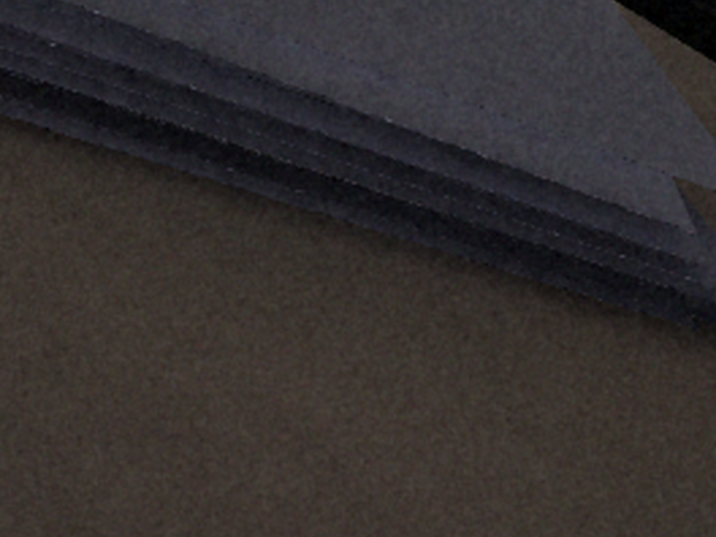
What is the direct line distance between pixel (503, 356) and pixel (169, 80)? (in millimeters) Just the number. 67
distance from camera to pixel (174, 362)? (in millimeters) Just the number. 325
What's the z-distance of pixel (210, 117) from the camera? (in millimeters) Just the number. 409
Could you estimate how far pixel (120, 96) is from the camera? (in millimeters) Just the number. 401
